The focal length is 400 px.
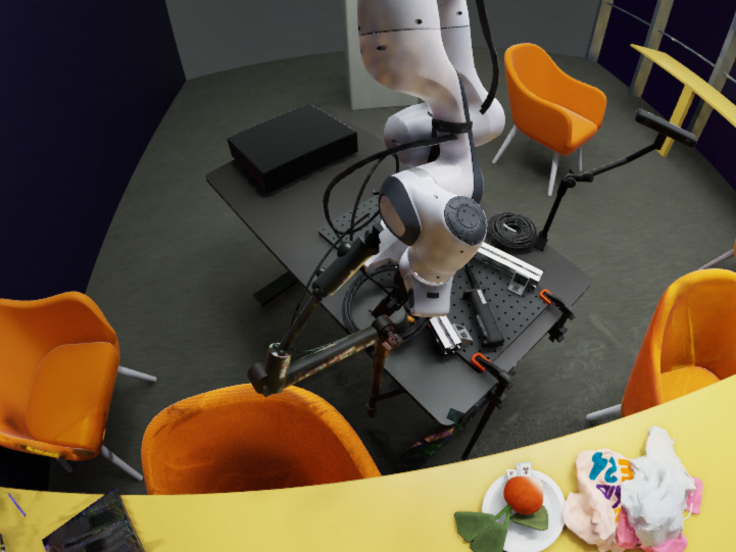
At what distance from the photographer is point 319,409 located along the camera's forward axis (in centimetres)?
75.9

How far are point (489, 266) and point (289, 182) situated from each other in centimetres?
69.8

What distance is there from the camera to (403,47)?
44.4cm

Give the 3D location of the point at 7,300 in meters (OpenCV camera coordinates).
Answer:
(-1.475, 0.044, 1.157)

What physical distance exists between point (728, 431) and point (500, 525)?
2.243 ft

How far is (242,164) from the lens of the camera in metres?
1.346

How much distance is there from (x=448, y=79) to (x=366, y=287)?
588 mm

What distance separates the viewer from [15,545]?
1.842 feet

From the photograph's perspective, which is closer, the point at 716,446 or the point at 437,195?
the point at 437,195

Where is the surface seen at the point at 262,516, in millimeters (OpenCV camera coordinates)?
(-216, 460, 656)

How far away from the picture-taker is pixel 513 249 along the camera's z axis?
1.033 meters

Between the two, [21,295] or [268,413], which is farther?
[21,295]

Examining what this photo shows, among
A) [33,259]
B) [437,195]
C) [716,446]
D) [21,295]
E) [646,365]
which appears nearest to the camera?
[437,195]

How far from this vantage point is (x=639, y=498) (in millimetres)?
527

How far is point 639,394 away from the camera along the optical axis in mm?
949

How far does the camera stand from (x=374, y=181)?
1274 millimetres

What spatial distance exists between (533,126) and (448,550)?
2202mm
